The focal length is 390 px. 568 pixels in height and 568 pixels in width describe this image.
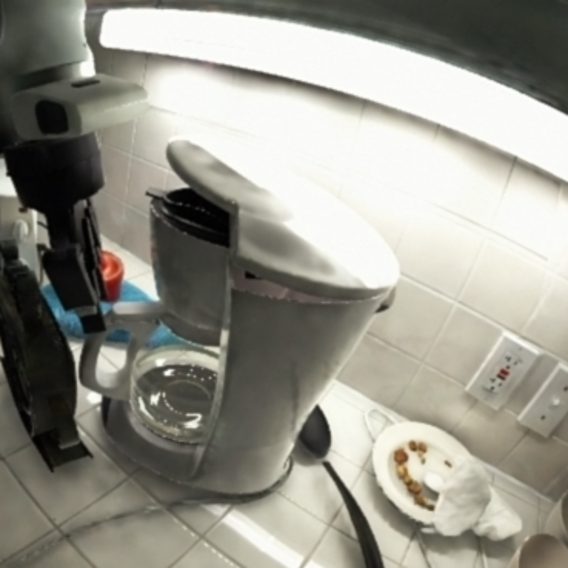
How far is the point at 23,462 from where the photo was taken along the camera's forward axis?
355mm

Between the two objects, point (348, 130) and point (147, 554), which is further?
point (348, 130)

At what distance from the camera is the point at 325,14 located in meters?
0.213

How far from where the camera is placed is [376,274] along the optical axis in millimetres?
301

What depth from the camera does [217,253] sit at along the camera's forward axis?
0.290 meters

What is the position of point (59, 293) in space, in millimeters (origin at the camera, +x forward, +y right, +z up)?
(256, -164, -9)

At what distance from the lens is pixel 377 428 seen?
59.8cm

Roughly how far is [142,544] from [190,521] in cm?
6.2

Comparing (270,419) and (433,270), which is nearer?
(270,419)

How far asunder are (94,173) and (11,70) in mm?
102

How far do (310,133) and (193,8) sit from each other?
318 millimetres

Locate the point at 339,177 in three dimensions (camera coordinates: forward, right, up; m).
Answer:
(0.558, 0.084, 0.153)

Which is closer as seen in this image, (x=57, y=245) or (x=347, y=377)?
(x=57, y=245)

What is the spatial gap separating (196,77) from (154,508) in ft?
2.161

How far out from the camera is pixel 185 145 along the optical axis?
30.4 centimetres

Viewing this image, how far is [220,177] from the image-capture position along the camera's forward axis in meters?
0.284

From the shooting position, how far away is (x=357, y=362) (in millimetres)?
640
